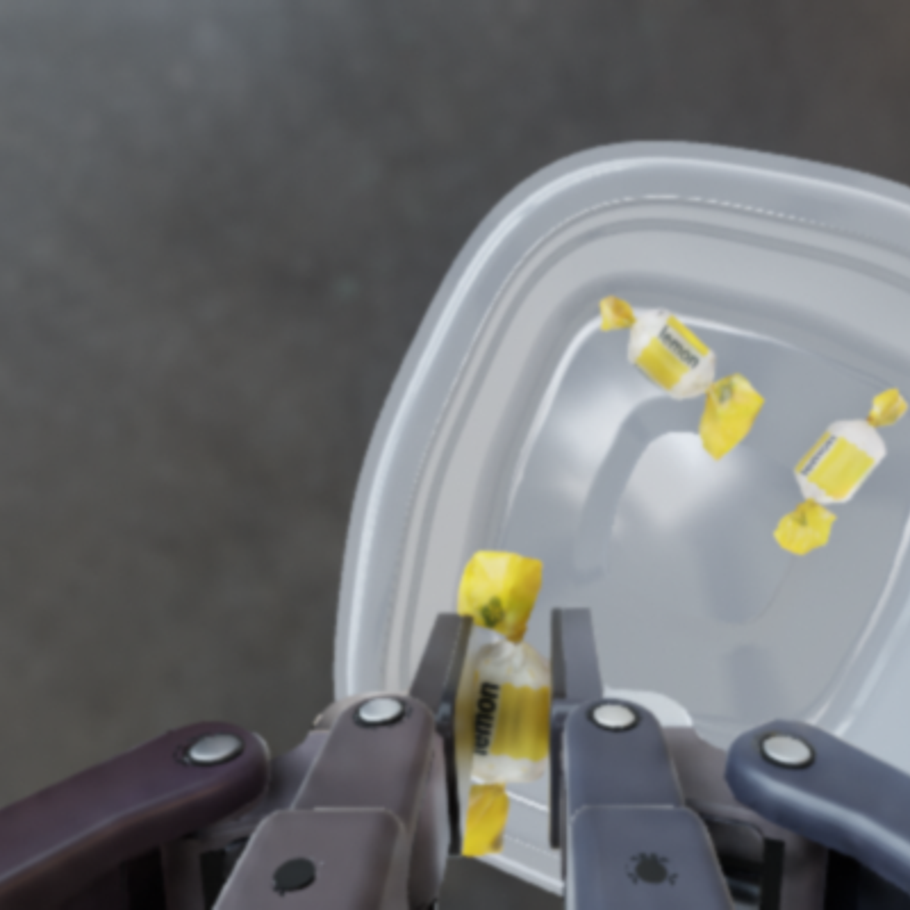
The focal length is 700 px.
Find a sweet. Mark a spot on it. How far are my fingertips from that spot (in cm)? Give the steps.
Where the fingertips would meet: pixel (512, 658), depth: about 12.9 cm
Sweet: pixel (840, 462), depth: about 19.0 cm
Ahead = object depth - fingertip depth = 19.0 - 12.9 = 6.1 cm
Right of the fingertips: about 8.6 cm
Down from the fingertips: about -3.5 cm
Total distance = sqrt(ahead^2 + right^2 + down^2) = sqrt(6.1^2 + 8.6^2 + (-3.5)^2) = 11.1 cm
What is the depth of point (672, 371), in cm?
18.6
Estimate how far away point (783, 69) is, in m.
0.186
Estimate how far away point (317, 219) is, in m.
0.192
